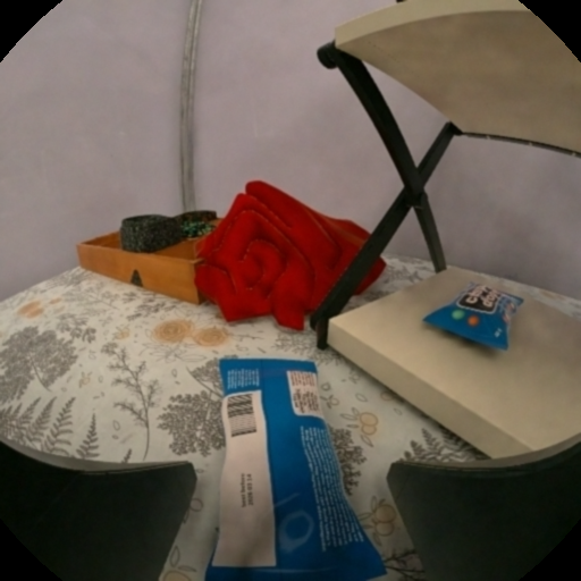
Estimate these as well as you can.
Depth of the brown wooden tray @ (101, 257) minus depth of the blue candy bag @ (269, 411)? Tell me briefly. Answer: It's 20.9 centimetres deeper.
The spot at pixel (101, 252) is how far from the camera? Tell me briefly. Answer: It's about 32.1 centimetres away.
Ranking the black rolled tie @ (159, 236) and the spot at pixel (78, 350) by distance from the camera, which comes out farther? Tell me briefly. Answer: It would be the black rolled tie @ (159, 236).
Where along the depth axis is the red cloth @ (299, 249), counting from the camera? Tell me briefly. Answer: About 25.4 centimetres.
